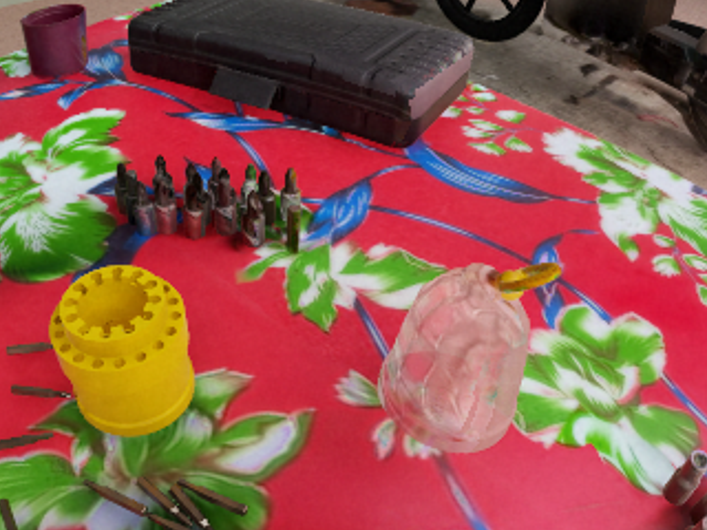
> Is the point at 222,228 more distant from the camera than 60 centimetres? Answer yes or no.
No.
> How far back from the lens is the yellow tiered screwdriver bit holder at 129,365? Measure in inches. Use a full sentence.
In this image, the depth of the yellow tiered screwdriver bit holder at 129,365 is roughly 7.8 inches.
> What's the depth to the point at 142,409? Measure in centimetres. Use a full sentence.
From where the picture was taken, the point at 142,409 is about 21.5 centimetres away.
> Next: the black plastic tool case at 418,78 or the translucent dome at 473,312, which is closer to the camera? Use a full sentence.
Weighing the black plastic tool case at 418,78 against the translucent dome at 473,312 for camera distance, the nearer is the translucent dome.
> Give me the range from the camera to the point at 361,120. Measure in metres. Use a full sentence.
Relative to the camera, the point at 361,120 sits at a depth of 0.391 metres.
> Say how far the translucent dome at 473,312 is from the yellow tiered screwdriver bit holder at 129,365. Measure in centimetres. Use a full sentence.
The yellow tiered screwdriver bit holder at 129,365 lies at a distance from the translucent dome at 473,312 of about 11.6 centimetres.
